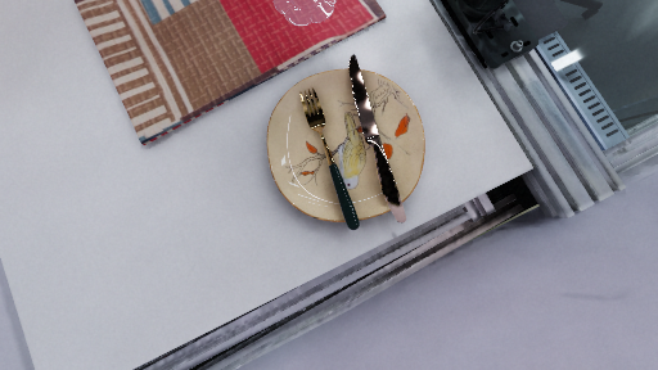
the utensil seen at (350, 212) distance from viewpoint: 0.248 metres
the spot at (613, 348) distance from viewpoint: 0.128 metres
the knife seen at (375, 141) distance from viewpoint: 0.263 metres
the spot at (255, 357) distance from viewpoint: 0.320 metres
